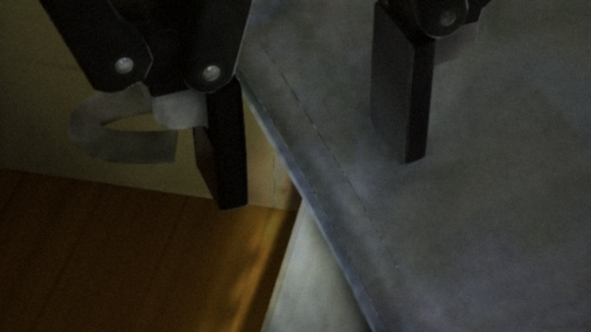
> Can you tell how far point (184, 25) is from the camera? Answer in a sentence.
It's 24.4 centimeters away.
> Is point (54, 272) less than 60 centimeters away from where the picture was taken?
Nope
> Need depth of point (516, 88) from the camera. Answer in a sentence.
Its depth is about 33.1 centimeters.
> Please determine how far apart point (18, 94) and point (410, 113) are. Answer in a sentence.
They're about 138.2 centimeters apart.
